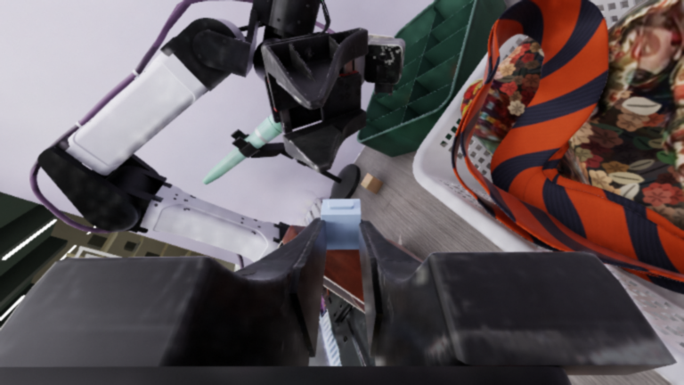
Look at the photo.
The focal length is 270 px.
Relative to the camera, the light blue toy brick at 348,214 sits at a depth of 14 cm.
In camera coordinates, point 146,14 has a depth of 57 cm.
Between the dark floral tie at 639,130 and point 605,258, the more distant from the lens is the dark floral tie at 639,130.
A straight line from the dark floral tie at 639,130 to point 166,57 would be 43 cm long.
